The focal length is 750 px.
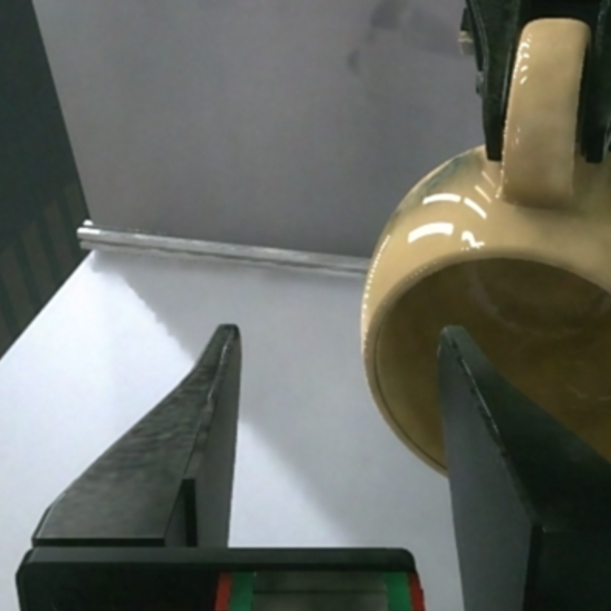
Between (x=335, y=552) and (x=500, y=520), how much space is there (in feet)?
0.129

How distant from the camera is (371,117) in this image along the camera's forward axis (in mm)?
856

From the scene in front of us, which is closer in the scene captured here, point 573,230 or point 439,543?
point 573,230

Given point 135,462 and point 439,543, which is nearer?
point 135,462

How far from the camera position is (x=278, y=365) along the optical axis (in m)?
0.896

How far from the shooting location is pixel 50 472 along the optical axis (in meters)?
0.795

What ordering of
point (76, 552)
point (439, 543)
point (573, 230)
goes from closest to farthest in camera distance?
1. point (76, 552)
2. point (573, 230)
3. point (439, 543)

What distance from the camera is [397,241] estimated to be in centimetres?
21.1

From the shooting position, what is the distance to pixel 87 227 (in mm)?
1083

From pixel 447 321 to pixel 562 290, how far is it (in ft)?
0.140

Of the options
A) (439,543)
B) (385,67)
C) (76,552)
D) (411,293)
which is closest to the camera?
(76,552)

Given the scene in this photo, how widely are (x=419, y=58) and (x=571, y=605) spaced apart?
0.744m

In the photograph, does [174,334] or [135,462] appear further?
[174,334]

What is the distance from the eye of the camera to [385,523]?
726mm

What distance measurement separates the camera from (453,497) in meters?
0.182

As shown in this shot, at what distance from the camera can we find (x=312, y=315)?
0.961m

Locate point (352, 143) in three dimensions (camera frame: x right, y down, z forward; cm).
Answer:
(5.6, -19.3, 88.4)

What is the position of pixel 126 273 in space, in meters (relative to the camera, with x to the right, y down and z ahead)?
(-0.250, -0.045, 1.056)

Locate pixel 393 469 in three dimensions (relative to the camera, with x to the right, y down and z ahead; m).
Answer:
(0.088, 0.162, 0.772)

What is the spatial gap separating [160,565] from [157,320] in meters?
0.873

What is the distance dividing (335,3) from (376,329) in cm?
66.0

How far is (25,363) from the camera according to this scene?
924 mm

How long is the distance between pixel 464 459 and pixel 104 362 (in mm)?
799
